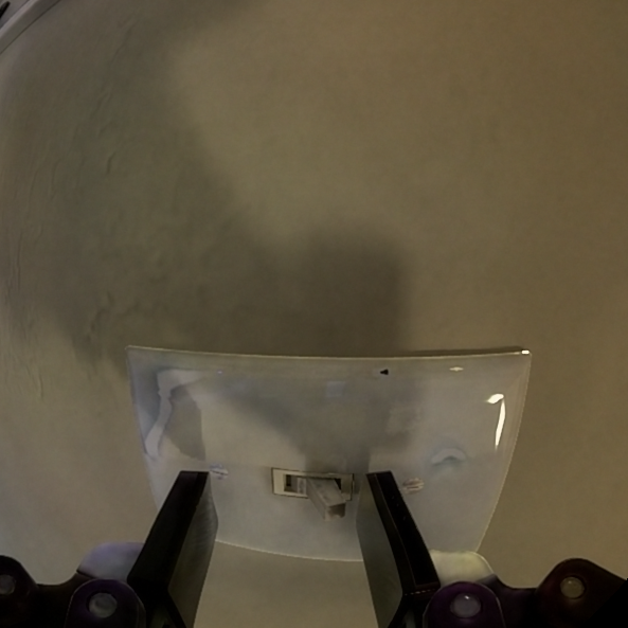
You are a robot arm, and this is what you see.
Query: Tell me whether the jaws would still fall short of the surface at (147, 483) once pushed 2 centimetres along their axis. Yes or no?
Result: Yes
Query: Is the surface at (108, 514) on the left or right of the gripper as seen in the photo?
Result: Measured against the claw, the surface at (108, 514) lies left.
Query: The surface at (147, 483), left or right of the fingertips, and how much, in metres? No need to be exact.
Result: To be in line with the surface at (147, 483), the fingertips should slide 0.06 metres left.
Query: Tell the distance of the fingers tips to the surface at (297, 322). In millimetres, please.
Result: From the fingertips, the distance to the surface at (297, 322) comes to 50 millimetres.
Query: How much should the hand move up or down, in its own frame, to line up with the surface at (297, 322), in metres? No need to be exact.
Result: In gripper coordinates, the vertical correction needed to align with the surface at (297, 322) is 0.05 metres up.
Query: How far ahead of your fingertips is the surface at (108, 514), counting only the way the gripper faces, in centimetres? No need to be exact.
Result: Along the gripper's pointing direction, the surface at (108, 514) lies ahead of the fingertips by 4 centimetres.
